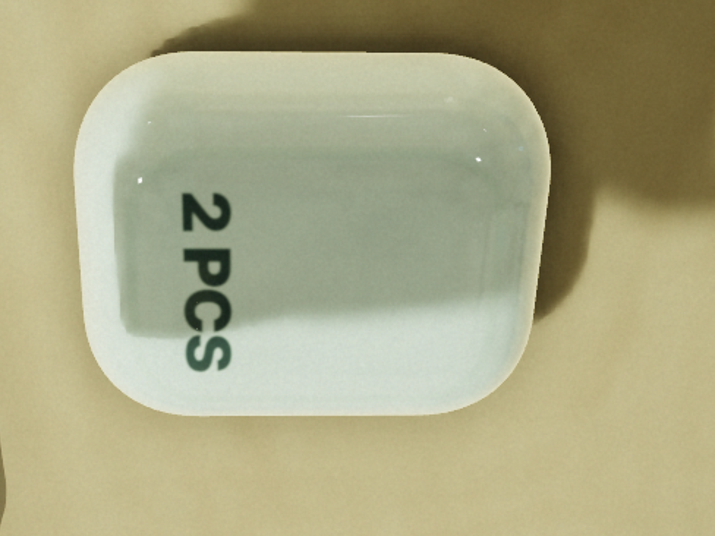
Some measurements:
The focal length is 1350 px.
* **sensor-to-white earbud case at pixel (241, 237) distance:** 14.5 cm
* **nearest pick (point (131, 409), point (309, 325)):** point (309, 325)
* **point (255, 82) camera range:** 14.3 cm
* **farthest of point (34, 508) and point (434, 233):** point (34, 508)
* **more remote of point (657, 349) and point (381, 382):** point (657, 349)
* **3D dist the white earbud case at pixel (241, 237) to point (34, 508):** 6.5 cm
